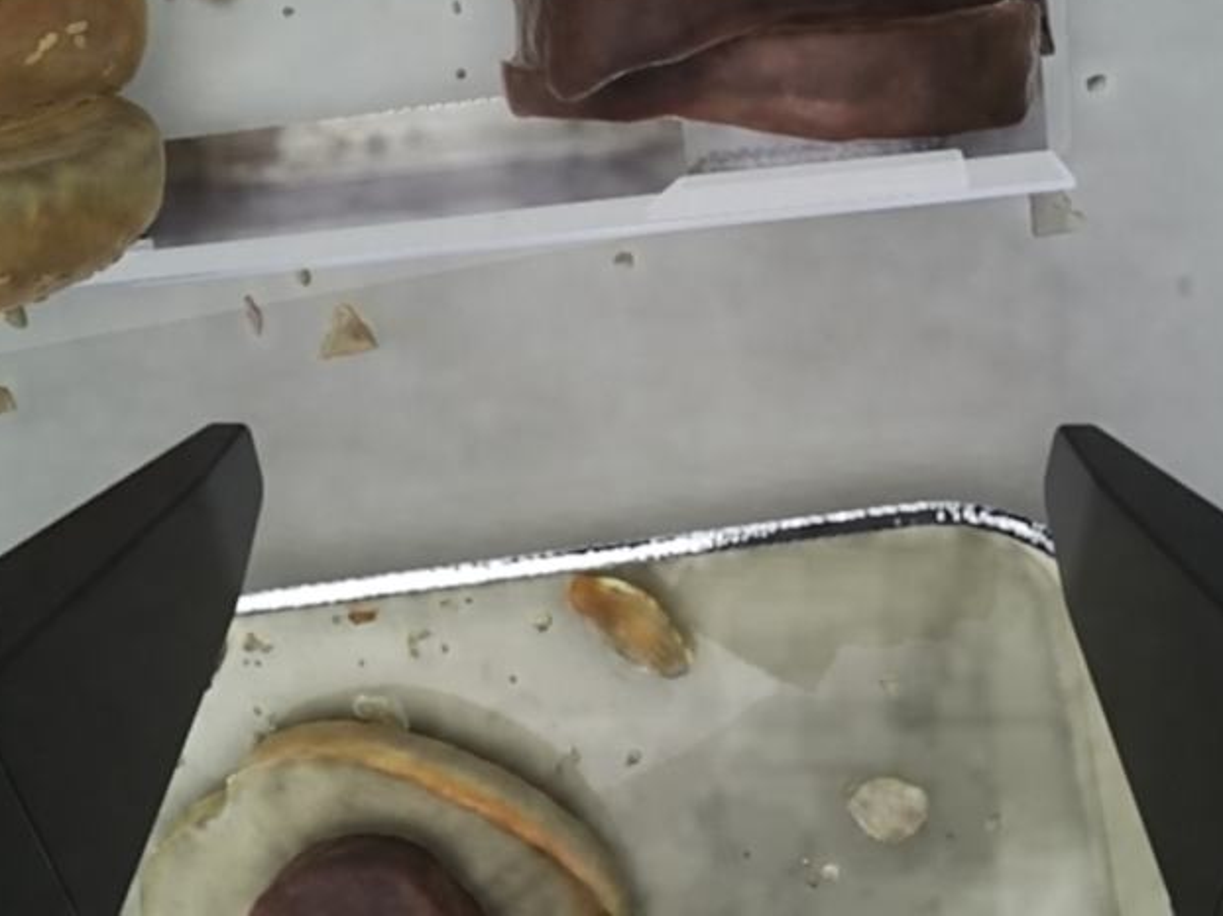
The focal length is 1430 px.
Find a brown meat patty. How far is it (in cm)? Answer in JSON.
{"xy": [911, 87], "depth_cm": 15.6}
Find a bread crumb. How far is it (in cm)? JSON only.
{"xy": [897, 810], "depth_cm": 23.8}
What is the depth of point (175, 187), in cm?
23.6
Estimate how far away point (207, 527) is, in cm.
13.9
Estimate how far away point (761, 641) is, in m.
0.239
